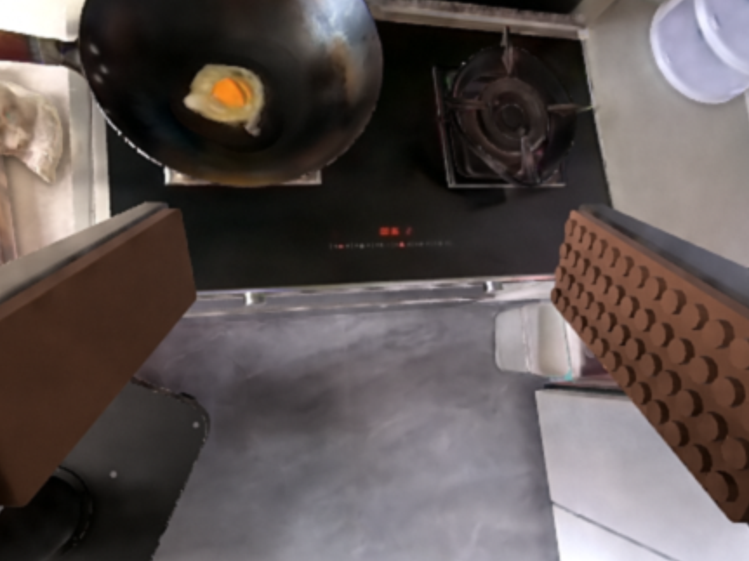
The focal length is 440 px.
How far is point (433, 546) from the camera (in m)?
1.457
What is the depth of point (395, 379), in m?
1.502
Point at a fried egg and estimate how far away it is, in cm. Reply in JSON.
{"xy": [221, 96], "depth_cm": 60.2}
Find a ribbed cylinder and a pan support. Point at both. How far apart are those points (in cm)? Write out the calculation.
Ribbed cylinder: at (701, 66), depth ≈ 84.9 cm
Pan support: at (546, 79), depth ≈ 78.5 cm
Difference in the image plane ≈ 33.3 cm
Depth difference = 84.9 - 78.5 = 6.4 cm
Total distance = sqrt(difference in the image plane^2 + depth difference^2) = sqrt(33.3^2 + 6.4^2) = 33.9 cm
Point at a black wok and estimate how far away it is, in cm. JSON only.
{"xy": [127, 61], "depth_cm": 54.5}
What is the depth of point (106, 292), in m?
0.063
